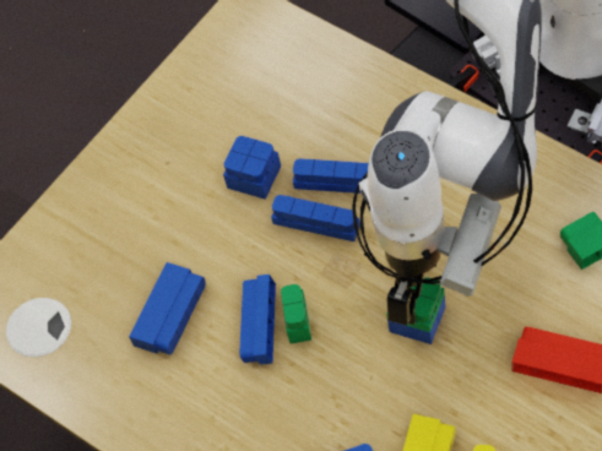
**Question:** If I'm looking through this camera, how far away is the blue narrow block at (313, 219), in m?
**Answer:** 2.2

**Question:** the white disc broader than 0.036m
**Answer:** Yes.

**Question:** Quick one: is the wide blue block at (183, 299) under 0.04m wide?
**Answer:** No.

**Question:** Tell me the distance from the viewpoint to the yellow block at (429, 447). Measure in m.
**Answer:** 2.0

